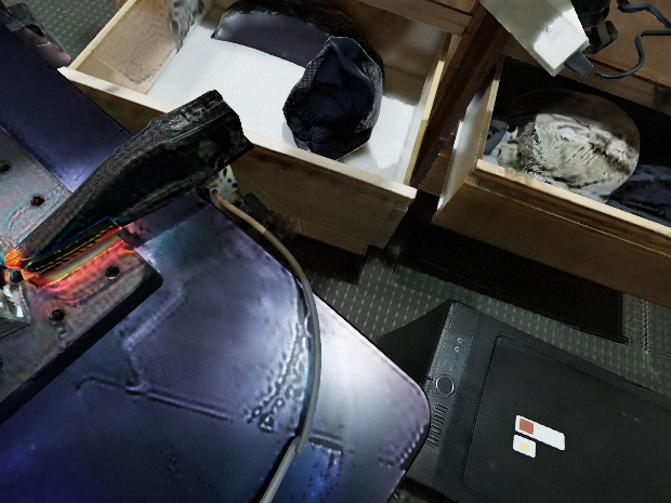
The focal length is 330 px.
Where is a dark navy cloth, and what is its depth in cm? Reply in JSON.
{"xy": [337, 124], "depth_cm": 66.8}
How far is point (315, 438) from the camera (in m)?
0.144
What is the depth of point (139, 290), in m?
0.146
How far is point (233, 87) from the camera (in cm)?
76.2
